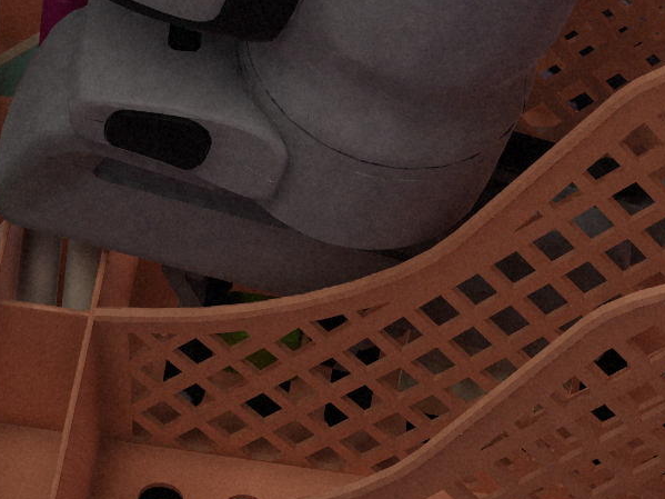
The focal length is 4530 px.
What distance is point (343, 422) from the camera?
1.446 metres

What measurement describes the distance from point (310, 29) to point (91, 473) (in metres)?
0.235

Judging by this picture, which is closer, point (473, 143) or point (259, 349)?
point (473, 143)

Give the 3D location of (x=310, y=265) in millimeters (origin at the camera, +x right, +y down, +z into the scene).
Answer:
(-7, 5, 1409)

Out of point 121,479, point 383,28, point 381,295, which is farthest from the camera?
point 121,479

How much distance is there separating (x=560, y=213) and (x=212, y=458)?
0.197m

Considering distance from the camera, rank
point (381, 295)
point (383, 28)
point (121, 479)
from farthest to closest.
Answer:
point (121, 479) → point (381, 295) → point (383, 28)

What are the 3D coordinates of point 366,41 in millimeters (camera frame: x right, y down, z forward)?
(10, -58, 1271)

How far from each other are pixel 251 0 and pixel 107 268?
0.593 feet

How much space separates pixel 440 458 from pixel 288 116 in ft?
0.357

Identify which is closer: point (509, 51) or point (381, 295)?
point (509, 51)

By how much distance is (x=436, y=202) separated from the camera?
1.340 m

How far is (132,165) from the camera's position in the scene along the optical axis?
138.4cm

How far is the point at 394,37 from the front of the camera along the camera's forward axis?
1265 millimetres

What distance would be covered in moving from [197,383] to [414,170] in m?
0.202

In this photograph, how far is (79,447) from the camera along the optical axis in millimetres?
1418

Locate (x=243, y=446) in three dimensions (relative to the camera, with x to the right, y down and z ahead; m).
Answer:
(-0.029, 0.064, 1.469)

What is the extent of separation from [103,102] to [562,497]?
0.227m

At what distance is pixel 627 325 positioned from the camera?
1228 millimetres

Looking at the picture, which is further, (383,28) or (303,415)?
(303,415)

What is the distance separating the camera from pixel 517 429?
4.207 feet

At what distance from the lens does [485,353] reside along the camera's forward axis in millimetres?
1396

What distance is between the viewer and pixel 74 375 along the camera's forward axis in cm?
144.3
